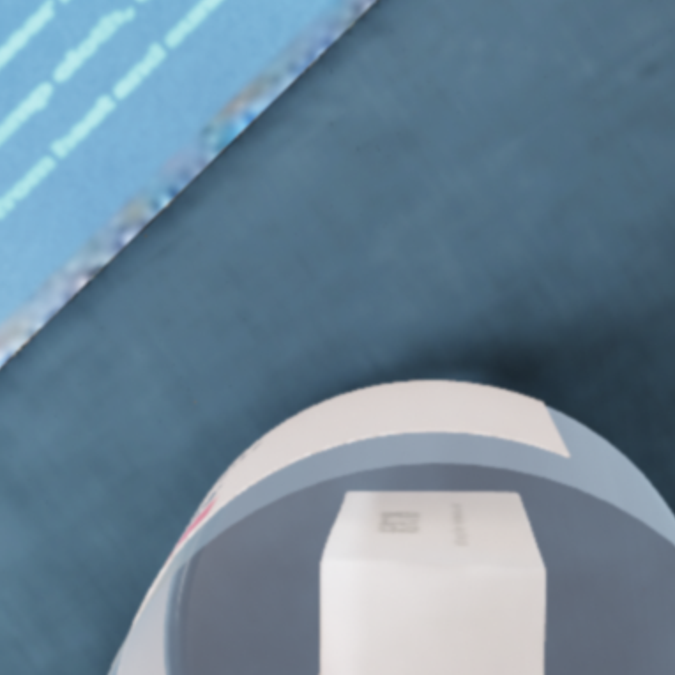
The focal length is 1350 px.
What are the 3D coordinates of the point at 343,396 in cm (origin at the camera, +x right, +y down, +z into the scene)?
(0.1, 0.9, 19.4)

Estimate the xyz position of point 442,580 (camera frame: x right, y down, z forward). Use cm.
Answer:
(1.1, 2.5, 13.9)

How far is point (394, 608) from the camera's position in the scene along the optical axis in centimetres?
14.0

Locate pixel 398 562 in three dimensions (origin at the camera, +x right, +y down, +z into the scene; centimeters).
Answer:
(0.6, 2.4, 14.0)

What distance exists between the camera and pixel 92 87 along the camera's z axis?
195 millimetres

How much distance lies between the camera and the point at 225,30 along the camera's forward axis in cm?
19.4

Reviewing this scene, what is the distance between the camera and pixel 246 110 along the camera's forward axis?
0.194m

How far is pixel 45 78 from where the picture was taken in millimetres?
196

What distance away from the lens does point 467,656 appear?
0.456 feet

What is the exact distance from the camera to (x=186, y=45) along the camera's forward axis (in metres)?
0.194

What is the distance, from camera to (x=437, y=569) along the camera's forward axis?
0.139m

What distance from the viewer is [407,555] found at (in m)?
0.142
